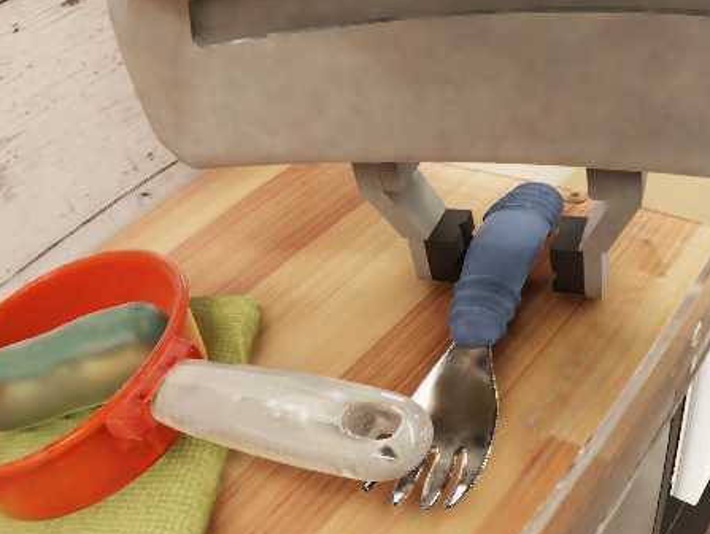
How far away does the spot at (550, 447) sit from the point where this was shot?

14.5 cm

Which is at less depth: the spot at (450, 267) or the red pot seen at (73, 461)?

The red pot seen at (73, 461)

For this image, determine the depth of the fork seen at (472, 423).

15.5 cm

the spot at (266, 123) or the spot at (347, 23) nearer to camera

The spot at (347, 23)

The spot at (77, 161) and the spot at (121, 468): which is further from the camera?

The spot at (77, 161)

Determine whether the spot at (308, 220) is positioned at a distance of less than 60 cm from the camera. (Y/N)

Y

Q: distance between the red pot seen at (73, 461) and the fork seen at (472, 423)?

9.5 cm

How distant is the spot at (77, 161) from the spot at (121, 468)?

17.5 cm

